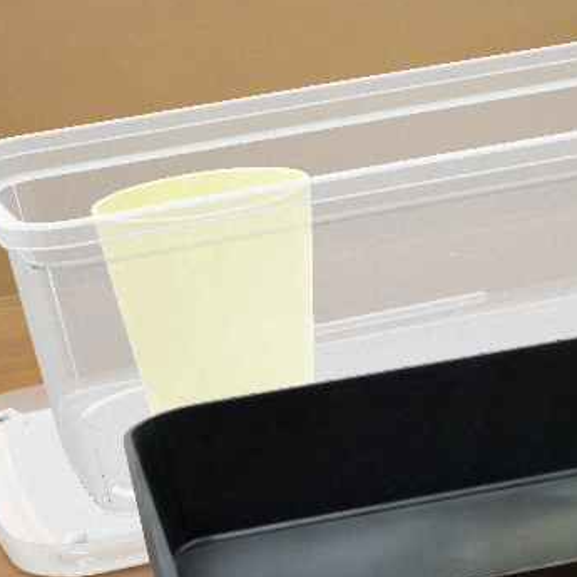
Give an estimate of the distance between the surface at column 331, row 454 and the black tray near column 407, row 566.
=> I'd say 6 cm.
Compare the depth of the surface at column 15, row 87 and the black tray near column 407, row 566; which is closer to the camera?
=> The black tray near column 407, row 566.
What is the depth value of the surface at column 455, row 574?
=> The surface at column 455, row 574 sits about 67 cm away.
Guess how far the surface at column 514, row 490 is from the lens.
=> Depth: 73 cm.
